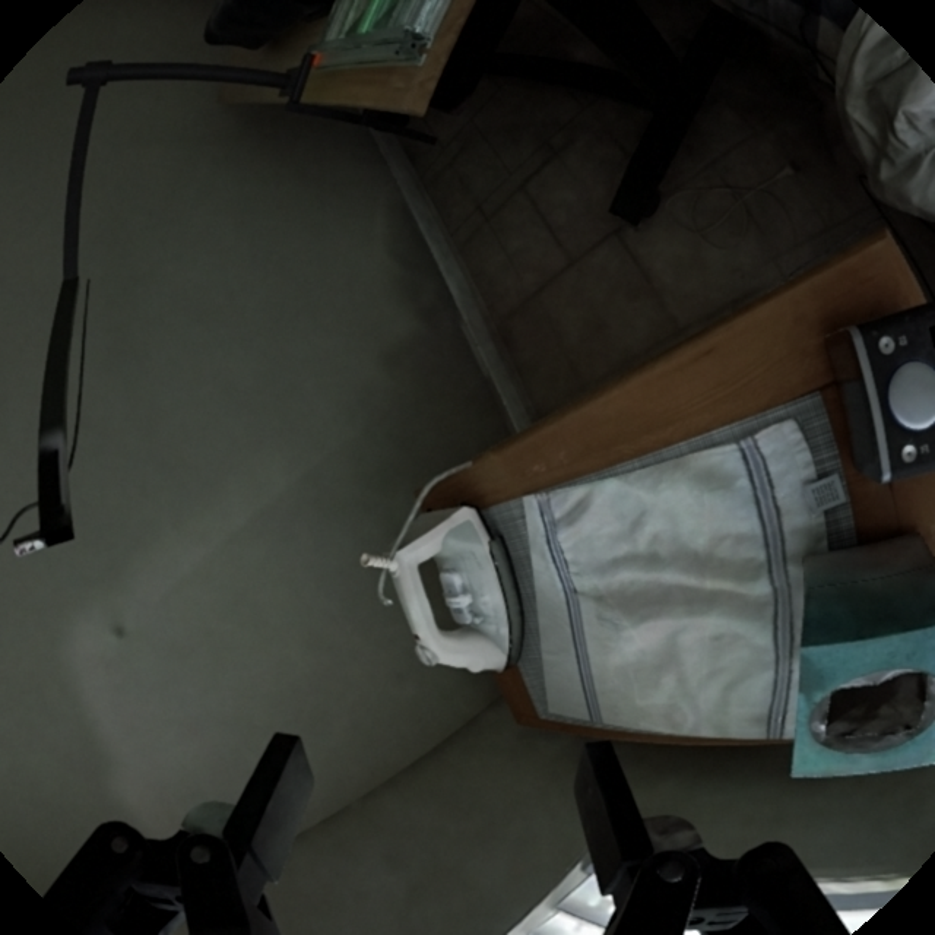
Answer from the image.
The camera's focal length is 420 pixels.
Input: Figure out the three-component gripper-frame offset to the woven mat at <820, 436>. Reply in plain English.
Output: 27.0cm to the right, 7.8cm up and 15.0cm forward, relative to the hand.
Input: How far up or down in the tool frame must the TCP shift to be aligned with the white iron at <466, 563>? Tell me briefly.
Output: Move 9.7cm down.
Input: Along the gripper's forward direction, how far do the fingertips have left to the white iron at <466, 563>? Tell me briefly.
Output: Approx. 38.3cm.
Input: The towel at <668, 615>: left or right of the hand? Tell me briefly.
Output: Right!
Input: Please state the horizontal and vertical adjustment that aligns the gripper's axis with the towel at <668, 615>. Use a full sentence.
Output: It's 20.5cm to the right and 10.9cm down in the gripper's frame.
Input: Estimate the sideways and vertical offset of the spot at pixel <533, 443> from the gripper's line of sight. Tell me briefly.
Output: Move 7.8cm to the right and 4.9cm up.
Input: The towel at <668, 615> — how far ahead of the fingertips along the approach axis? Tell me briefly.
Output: Approximately 25.1cm.
